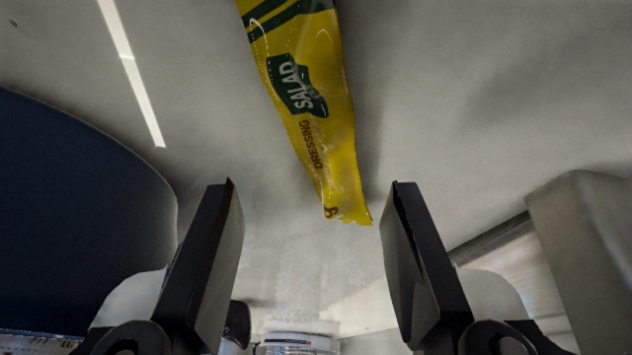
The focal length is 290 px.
<question>What's the straight distance from the yellow packet at <300, 78> over to the white container at <299, 339>, in cm? Just the number.</question>
<answer>80</answer>
<question>So how far away from us is the surface at <329, 261> in this picture, in cm? Just the number.</question>
<answer>23</answer>
<question>What distance is the white container at <299, 339> from the camera at, in cm? Just the number.</question>
<answer>74</answer>
<question>For this photo, is the yellow packet at <300, 78> or the surface at <534, 123> closer to the camera?</question>
<answer>yellow packet at <300, 78></answer>
<question>What is the depth value of the surface at <145, 12>, in cm? Just the number.</question>
<answer>7</answer>
<question>Determine the distance from the surface at <534, 123> to the surface at <420, 119>. Measure in cm. Just the number.</question>
<answer>4</answer>
<question>In the actual world, the surface at <145, 12> is how far from the surface at <14, 172>, in cm? Just the number.</question>
<answer>6</answer>
<question>how far behind the surface at <14, 172>, depth-wise, is the surface at <459, 191>, in cm? Just the number.</question>
<answer>5</answer>
